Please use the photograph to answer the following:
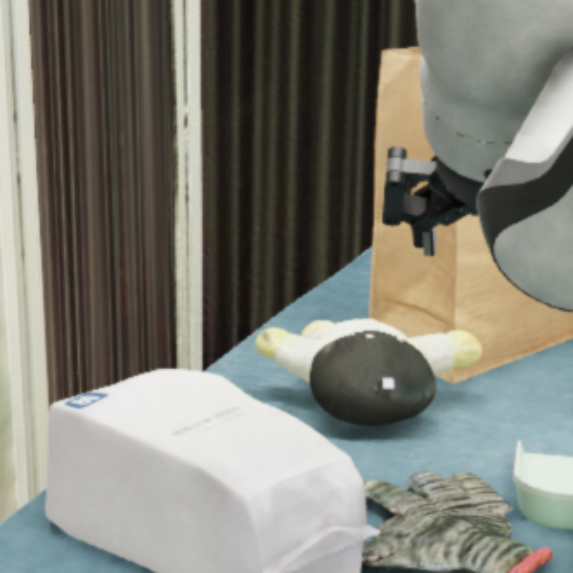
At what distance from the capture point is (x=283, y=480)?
1.16m

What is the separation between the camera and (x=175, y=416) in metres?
1.23

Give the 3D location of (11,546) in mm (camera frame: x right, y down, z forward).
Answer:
(-189, 178, 1279)

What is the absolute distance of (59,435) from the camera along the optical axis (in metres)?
1.27

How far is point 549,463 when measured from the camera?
1.39m

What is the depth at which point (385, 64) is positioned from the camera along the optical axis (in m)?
1.50

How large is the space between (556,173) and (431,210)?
30.6cm

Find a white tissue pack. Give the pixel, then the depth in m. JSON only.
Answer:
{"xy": [210, 480], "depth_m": 1.164}

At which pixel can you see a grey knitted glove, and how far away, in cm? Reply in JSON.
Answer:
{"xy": [445, 540], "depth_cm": 124.9}

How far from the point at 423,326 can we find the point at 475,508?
0.28 meters

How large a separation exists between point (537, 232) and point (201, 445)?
371 mm

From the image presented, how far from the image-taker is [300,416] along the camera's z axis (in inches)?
58.11

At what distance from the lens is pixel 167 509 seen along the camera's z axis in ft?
3.97

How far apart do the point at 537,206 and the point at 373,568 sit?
0.44 meters

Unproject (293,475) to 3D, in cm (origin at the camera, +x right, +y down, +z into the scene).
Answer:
(0.4, 11.9, 116.5)

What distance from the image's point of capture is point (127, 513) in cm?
124.2
